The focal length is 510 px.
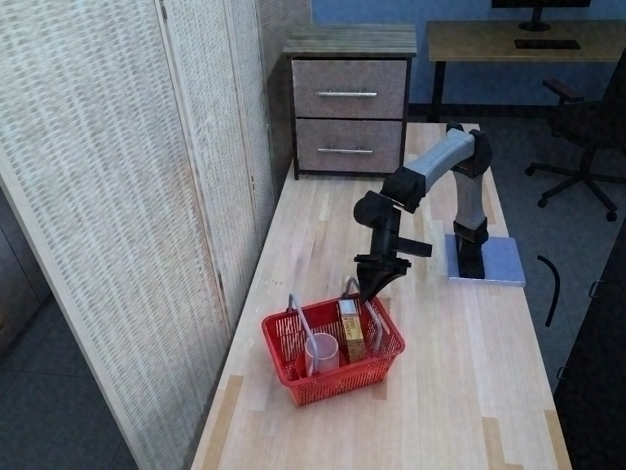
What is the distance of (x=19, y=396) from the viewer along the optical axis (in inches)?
84.62

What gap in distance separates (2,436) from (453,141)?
2.015 m

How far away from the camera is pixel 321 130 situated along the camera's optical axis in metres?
1.787

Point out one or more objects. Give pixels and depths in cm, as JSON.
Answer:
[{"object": "brown drawer chest", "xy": [368, 73], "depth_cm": 163.2}, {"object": "red basket", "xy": [323, 316], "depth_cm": 122.8}]

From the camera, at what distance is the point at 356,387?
1174mm

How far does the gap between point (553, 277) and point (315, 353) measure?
1.951 m

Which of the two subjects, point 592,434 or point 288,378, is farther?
point 592,434

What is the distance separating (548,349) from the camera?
2.214 m

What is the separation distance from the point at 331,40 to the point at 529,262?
1.636m

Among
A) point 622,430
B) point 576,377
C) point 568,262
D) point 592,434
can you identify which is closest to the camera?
point 622,430

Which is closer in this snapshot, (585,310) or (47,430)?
(47,430)

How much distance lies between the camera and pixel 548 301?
243.7cm

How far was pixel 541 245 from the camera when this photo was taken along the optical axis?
2.766 meters

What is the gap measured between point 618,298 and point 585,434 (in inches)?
17.66

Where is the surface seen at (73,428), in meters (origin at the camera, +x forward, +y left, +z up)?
(2.016, 0.940, -0.761)

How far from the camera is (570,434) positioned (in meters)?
1.618

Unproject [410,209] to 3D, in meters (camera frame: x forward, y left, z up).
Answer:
(1.071, -0.203, 0.054)

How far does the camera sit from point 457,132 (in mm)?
1166
